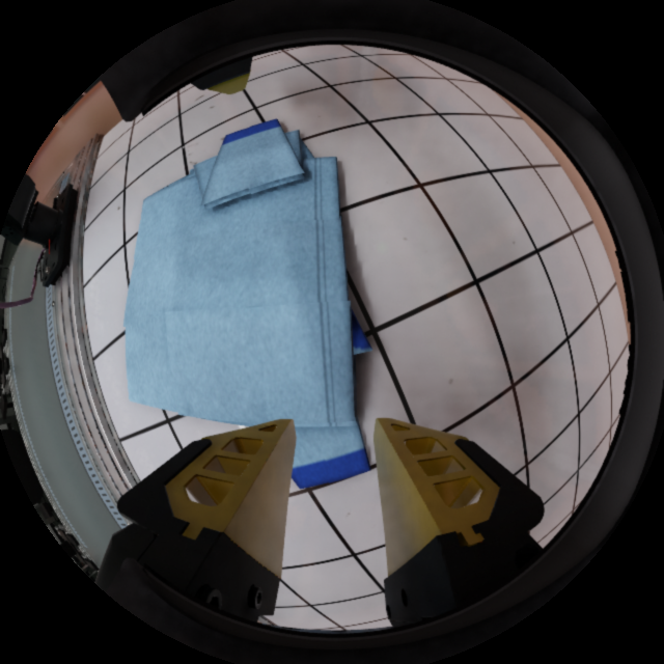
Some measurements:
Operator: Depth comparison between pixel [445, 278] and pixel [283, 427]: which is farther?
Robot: pixel [445, 278]
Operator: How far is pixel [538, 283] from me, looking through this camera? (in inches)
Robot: 6.7
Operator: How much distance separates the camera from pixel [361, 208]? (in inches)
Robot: 7.0
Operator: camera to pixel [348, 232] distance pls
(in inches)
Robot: 7.0
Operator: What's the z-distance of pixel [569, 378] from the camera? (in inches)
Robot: 6.5
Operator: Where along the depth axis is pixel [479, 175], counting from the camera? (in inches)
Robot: 7.0
